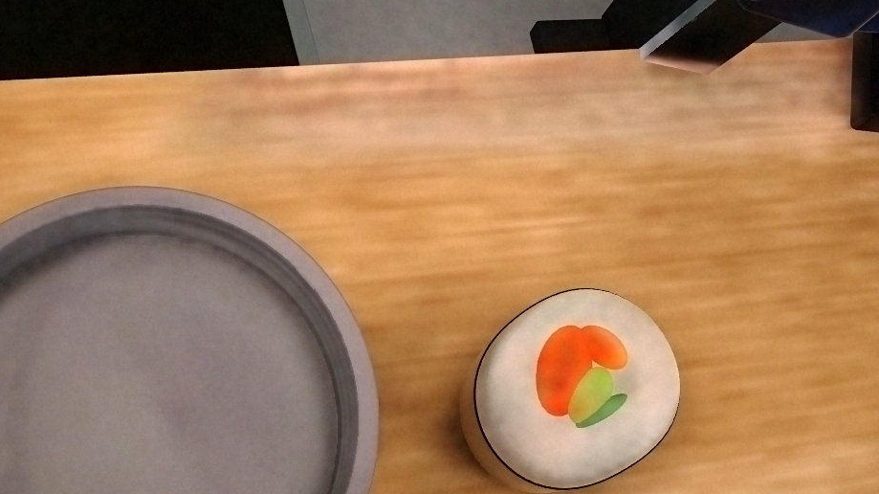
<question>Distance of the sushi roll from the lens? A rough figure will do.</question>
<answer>18 centimetres.</answer>
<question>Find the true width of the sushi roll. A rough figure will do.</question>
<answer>4 centimetres.</answer>
